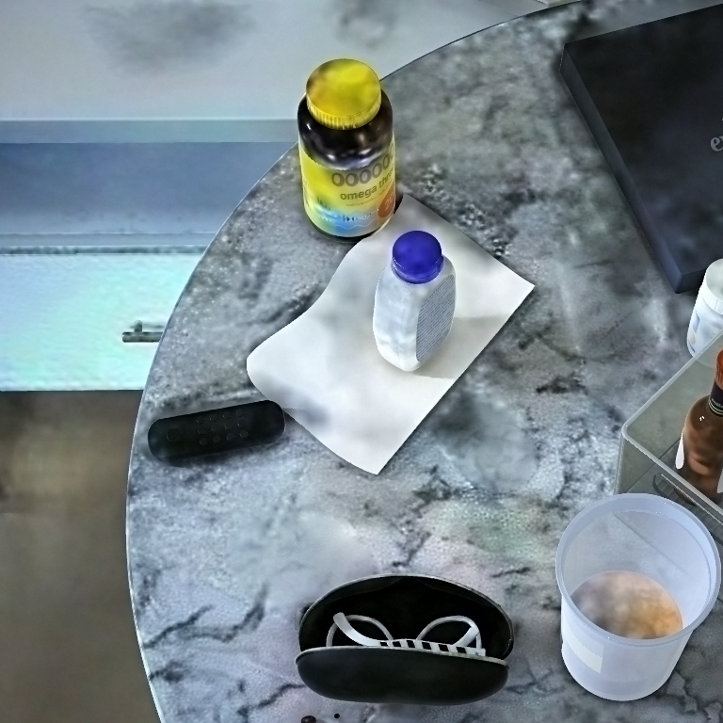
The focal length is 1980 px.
**Question:** Please work out how wide the translucent plastic container at x=614, y=609 is.
**Answer:** ~0.11 meters.

**Question:** how far away is the open black spectacle case at x=367, y=666 from the camera in this shot
**Answer:** ~1.40 meters.

